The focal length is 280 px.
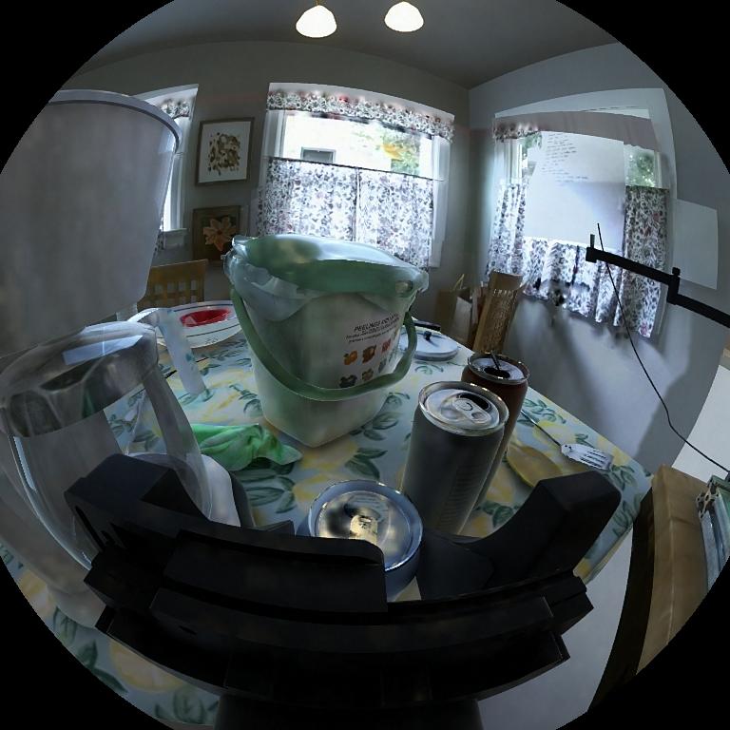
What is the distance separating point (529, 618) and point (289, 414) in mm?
322

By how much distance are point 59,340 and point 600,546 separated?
18.58 inches

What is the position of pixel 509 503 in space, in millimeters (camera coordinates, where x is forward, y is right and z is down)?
(260, 159, 153)

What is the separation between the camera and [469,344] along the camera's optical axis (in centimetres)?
156.0

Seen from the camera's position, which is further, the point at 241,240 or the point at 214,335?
the point at 214,335

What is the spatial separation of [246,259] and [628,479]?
55.7 cm

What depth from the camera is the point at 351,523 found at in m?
0.114

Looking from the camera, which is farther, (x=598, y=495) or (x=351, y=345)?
(x=351, y=345)

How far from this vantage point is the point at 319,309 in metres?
0.256

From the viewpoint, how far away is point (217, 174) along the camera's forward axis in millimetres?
1236

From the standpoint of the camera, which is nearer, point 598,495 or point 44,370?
point 598,495

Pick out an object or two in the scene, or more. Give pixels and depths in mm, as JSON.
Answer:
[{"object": "chair", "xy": [509, 282], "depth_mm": 1224}, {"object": "silver can", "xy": [436, 480], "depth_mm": 151}, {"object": "pale green container", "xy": [272, 303], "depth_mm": 229}]

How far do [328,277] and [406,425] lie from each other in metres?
0.250

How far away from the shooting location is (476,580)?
6.0cm

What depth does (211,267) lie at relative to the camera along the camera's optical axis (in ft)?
4.733

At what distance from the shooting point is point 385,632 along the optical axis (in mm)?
20

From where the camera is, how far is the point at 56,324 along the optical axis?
6.3cm

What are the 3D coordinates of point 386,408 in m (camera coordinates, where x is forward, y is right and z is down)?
(0.436, 0.033, 0.067)
